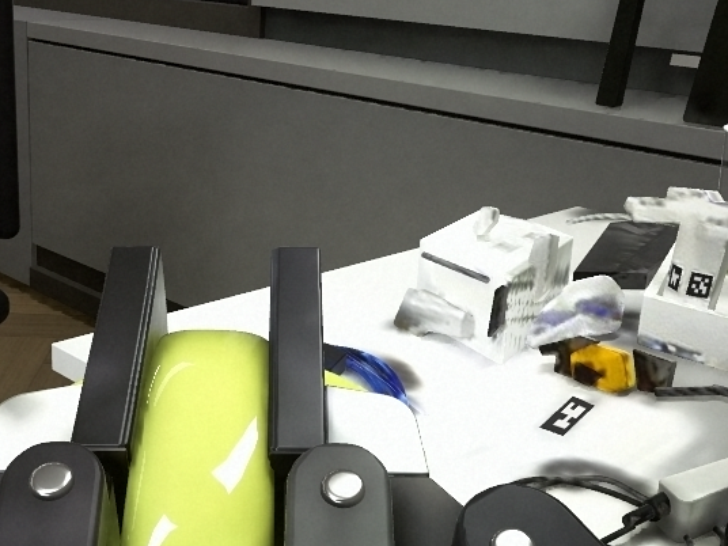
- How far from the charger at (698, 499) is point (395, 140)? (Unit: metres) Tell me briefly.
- The 3D distance between point (395, 140) and the charger at (698, 499) comes to 1.527 metres.
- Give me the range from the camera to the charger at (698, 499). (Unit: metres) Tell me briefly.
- From the lens, the charger at (698, 499) is about 0.591 metres away.
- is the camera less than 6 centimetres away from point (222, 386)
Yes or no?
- No
